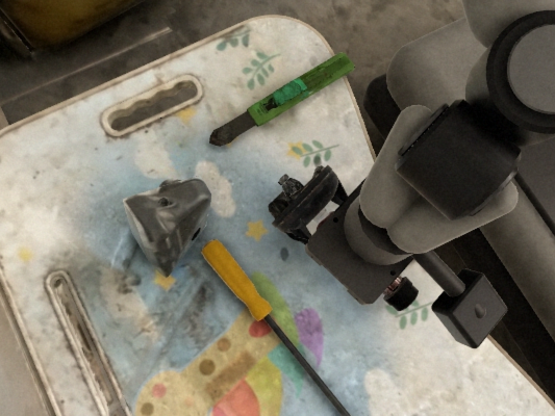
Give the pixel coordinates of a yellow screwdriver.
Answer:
(219, 259)

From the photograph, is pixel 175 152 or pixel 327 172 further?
pixel 175 152

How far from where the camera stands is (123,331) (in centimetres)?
53.4

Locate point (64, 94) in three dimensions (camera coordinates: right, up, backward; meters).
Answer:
(-0.314, 0.168, -0.873)

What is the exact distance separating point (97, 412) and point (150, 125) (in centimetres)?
27.5

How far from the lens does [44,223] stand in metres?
0.561

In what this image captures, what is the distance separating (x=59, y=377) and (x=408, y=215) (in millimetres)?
342

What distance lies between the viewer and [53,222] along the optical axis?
562mm

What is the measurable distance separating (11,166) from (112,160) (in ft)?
0.318

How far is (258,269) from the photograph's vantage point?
1.829ft

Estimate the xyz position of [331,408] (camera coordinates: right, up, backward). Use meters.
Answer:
(0.048, -0.177, -0.523)

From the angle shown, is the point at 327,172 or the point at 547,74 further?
the point at 327,172

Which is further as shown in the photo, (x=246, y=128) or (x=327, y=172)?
(x=246, y=128)

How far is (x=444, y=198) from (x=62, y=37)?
0.721 metres

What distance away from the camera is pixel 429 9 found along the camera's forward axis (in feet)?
3.112

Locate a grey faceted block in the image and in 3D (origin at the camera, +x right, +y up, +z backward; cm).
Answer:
[172, 207], at (-9.0, 0.0, -50.9)

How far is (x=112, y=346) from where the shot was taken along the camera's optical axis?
53.0 centimetres

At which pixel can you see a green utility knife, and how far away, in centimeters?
[268, 108], 60.4 centimeters

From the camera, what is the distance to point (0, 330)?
1.658 feet

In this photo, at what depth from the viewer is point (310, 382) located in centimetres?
52.9
